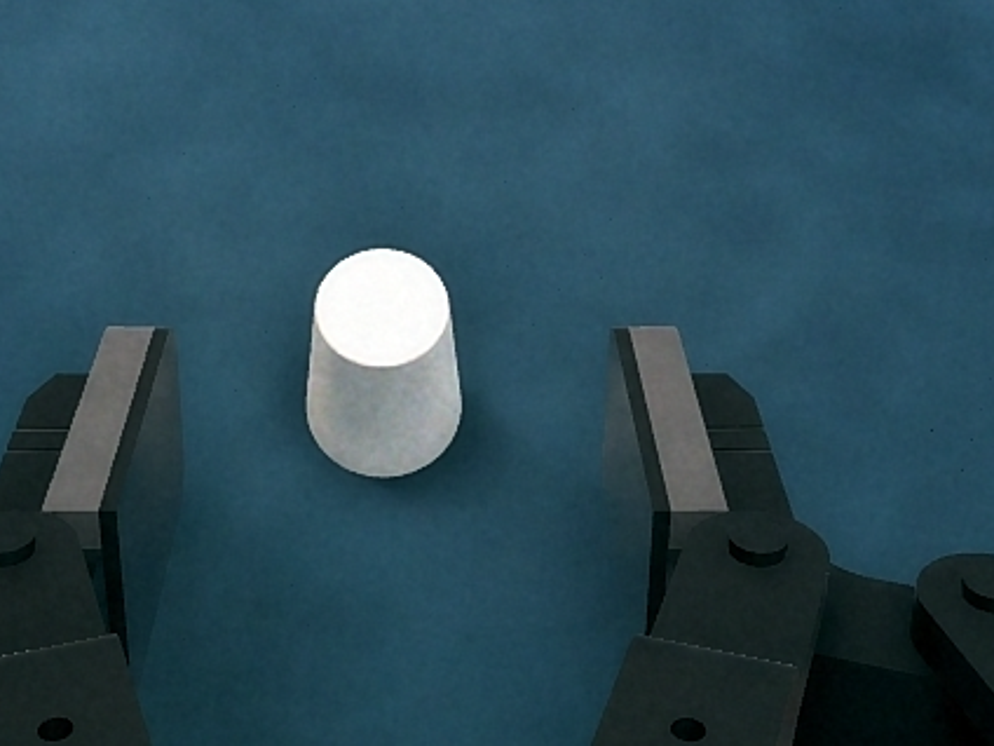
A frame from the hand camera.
Q: The small white tapered cylinder — how wide is it in reality (cm)?
A: 1.7 cm.
Q: From the camera, how far is the small white tapered cylinder (cm)?
A: 21.5 cm.
